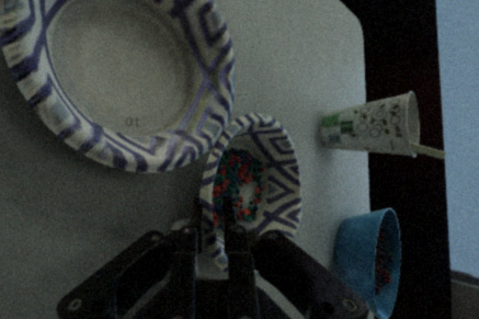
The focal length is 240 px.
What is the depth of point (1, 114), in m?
0.13
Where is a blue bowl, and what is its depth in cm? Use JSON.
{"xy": [348, 241], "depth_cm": 39.2}
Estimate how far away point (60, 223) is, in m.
0.15
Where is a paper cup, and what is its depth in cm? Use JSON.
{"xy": [380, 126], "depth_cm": 31.5}
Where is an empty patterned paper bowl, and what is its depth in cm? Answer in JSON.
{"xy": [163, 81], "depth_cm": 19.6}
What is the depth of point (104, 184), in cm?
16.4
